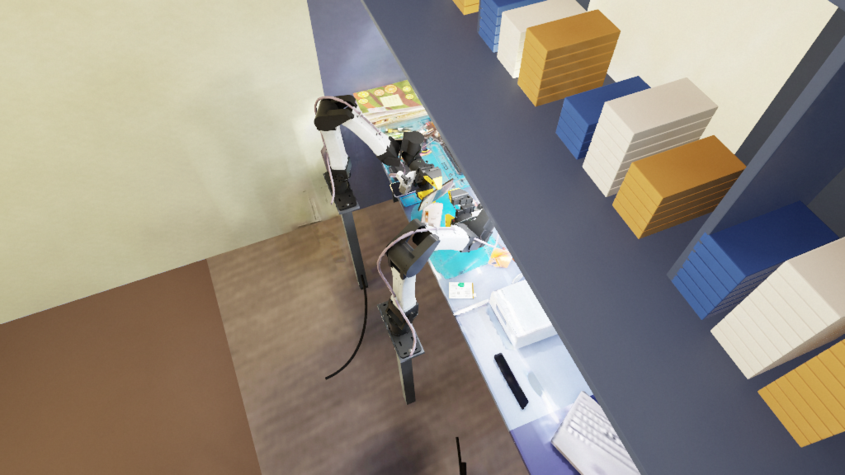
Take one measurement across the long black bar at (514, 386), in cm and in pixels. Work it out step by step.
Actual size ≈ 17.1 cm
Opposite edges: (496, 354), (525, 406)
Size in the image = sqrt((525 - 496)^2 + (406 - 354)^2) = 60 px
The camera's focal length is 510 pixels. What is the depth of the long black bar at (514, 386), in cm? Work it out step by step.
Distance from the camera = focal length * actual size / size in the image = 510 * 17.1 / 60 = 145.3 cm
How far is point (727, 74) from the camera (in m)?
0.932
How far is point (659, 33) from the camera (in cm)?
105.3
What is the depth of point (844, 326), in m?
0.714
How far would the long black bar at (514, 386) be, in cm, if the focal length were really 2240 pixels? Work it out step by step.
Distance from the camera = focal length * actual size / size in the image = 2240 * 17.1 / 60 = 638.4 cm
